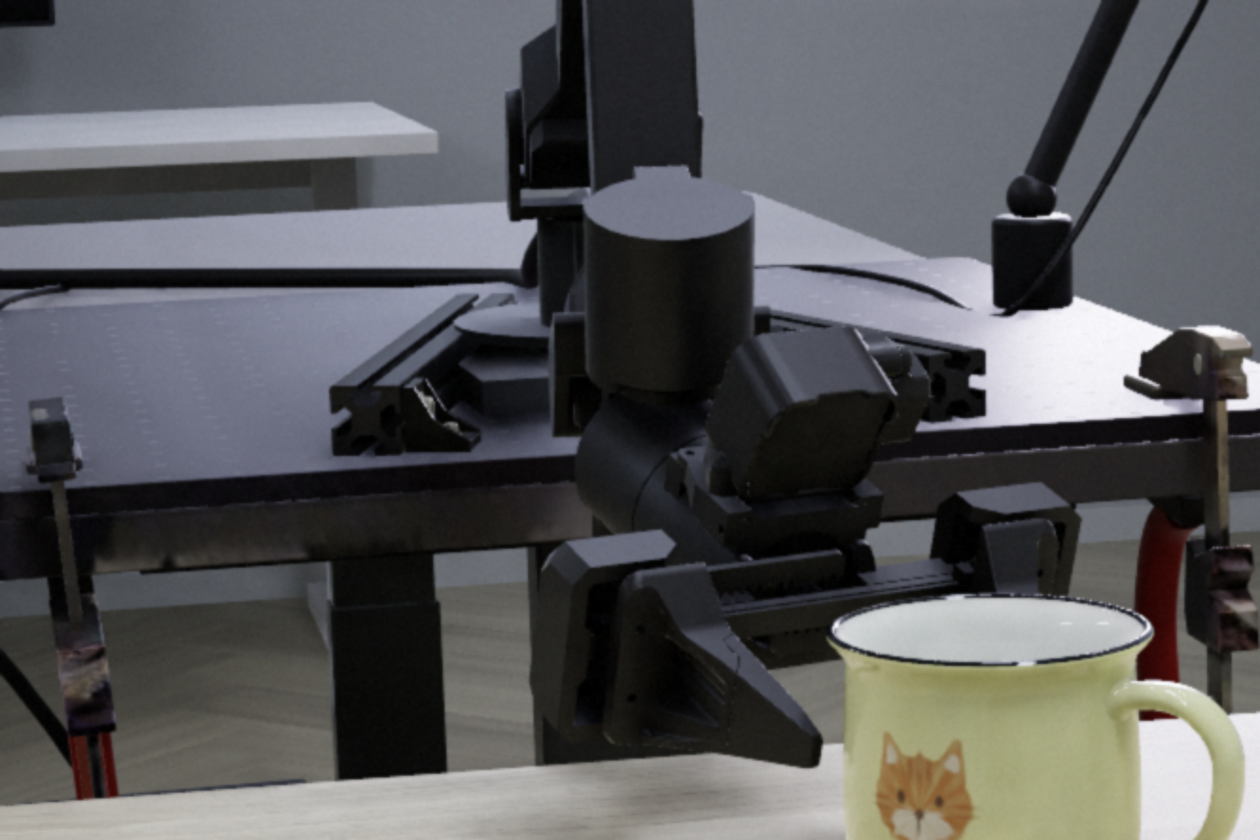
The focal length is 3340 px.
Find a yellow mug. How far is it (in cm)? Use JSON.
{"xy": [933, 744], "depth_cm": 94.9}
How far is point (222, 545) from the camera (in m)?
1.370
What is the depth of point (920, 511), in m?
1.435
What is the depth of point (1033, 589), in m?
1.074
